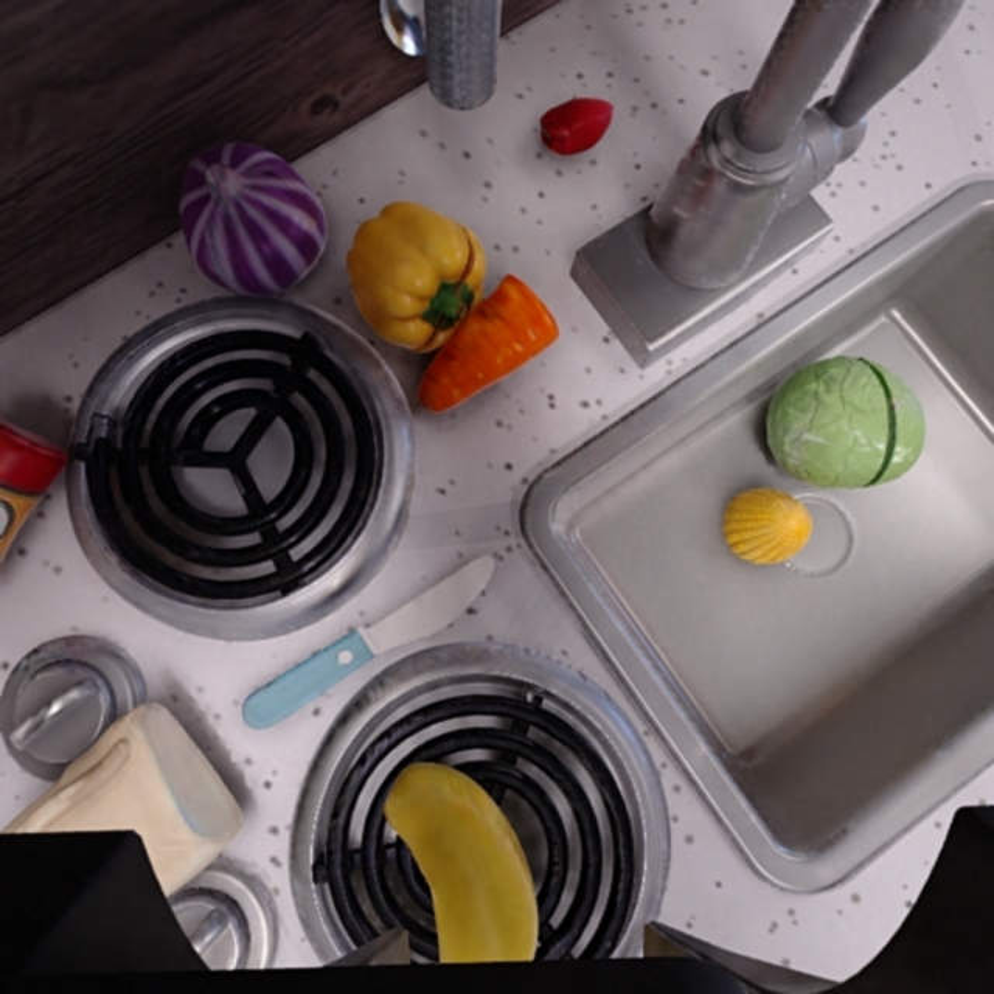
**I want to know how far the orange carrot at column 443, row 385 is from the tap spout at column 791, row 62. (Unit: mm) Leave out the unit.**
139

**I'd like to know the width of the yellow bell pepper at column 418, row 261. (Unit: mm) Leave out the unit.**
48

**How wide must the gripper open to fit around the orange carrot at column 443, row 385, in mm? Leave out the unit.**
26

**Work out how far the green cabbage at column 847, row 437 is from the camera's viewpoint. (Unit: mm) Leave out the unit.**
265

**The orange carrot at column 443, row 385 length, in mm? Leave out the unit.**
58

